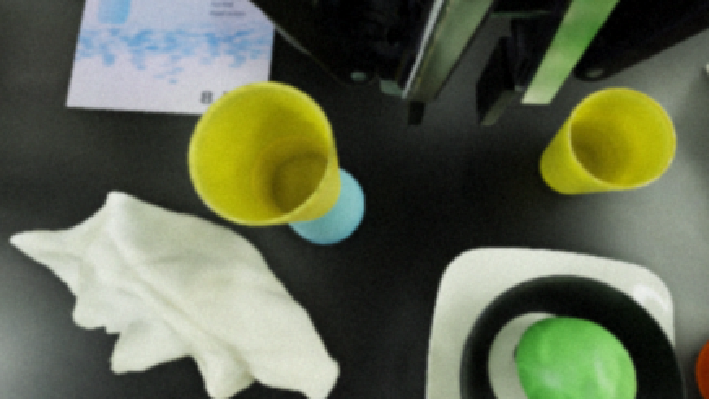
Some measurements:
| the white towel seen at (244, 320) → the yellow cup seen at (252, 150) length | 13.1 centimeters |
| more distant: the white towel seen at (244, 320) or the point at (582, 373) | the white towel seen at (244, 320) |
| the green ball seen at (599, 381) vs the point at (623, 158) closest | the green ball seen at (599, 381) |
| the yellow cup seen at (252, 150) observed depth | 23.6 centimeters |
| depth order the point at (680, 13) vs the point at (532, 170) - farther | the point at (532, 170) |
